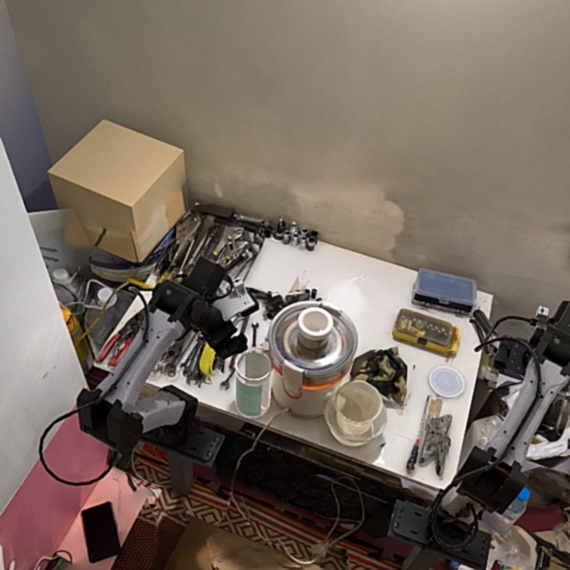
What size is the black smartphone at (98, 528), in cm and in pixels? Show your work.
Actual size ≈ 13.6 cm
Opposite edges: (94, 505), (105, 558)
Apparent size = √((105 - 94)² + (558 - 505)²) = 54 px
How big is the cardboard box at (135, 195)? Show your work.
Actual size ≈ 34.0 cm
Opposite edges: (74, 145), (174, 227)
Apparent size = √((174 - 74)² + (227 - 145)²) = 129 px
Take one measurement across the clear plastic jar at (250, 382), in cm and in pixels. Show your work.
Actual size ≈ 8.1 cm
Opposite edges: (235, 382), (271, 382)
Apparent size = 271 - 235 = 36 px
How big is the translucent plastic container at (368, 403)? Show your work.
Actual size ≈ 10.1 cm
Opposite edges: (336, 392), (374, 419)
Apparent size = √((374 - 336)² + (419 - 392)²) = 47 px
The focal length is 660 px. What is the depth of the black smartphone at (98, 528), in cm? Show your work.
Distance from the camera = focal length · actual size / apparent size = 660 · 13.6 / 54 = 166.2 cm
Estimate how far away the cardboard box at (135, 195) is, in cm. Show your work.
Distance from the camera = focal length · actual size / apparent size = 660 · 34.0 / 129 = 174.0 cm
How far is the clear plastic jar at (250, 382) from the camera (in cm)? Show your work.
Distance from the camera = focal length · actual size / apparent size = 660 · 8.1 / 36 = 148.5 cm
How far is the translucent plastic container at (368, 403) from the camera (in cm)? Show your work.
Distance from the camera = focal length · actual size / apparent size = 660 · 10.1 / 47 = 141.8 cm
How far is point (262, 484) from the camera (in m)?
1.807
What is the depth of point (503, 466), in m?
1.040
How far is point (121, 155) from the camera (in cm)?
171.8
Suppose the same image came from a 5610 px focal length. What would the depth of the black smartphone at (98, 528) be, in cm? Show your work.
Distance from the camera = focal length · actual size / apparent size = 5610 · 13.6 / 54 = 1412.9 cm
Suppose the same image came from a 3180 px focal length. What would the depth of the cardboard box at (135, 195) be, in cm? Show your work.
Distance from the camera = focal length · actual size / apparent size = 3180 · 34.0 / 129 = 838.1 cm
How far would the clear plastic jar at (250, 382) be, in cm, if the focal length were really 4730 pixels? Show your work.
Distance from the camera = focal length · actual size / apparent size = 4730 · 8.1 / 36 = 1064.2 cm
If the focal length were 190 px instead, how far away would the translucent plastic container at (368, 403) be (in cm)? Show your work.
Distance from the camera = focal length · actual size / apparent size = 190 · 10.1 / 47 = 40.8 cm
